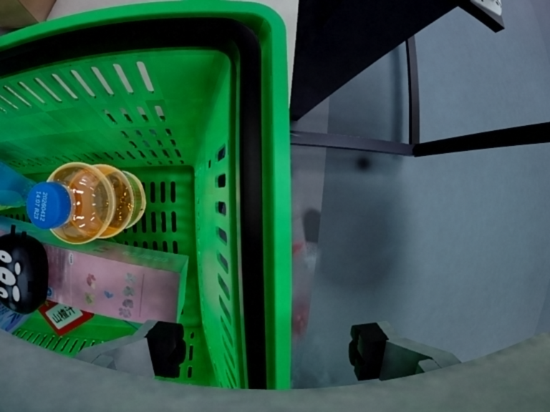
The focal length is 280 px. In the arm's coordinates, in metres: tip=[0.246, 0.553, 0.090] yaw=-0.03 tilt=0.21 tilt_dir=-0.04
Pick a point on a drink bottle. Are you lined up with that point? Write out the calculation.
Drink bottle: at (100, 192)
Spot straight below the gripper: (262, 330)
Error right in the image ~ -0.098 m
Error up in the image ~ 0.060 m
Image right, in the arm's axes = (cos(yaw), sin(yaw)) = (cos(-0.03), sin(-0.03)) = (1.000, -0.030)
Image up, in the arm's axes = (-sin(yaw), cos(yaw)) = (0.030, 1.000)
Move = error right * image right + error up * image up = -0.098 * (1.000, -0.030) + 0.060 * (0.030, 1.000) = (-0.096, 0.063) m
Target = tip + move = (0.246, 0.553) + (-0.096, 0.063) = (0.150, 0.616) m
Distance to move = sqrt((-0.096)**2 + 0.063**2) = 0.115 m
Lined up (within 0.02 m)? 0.115 >= 0.02, so no
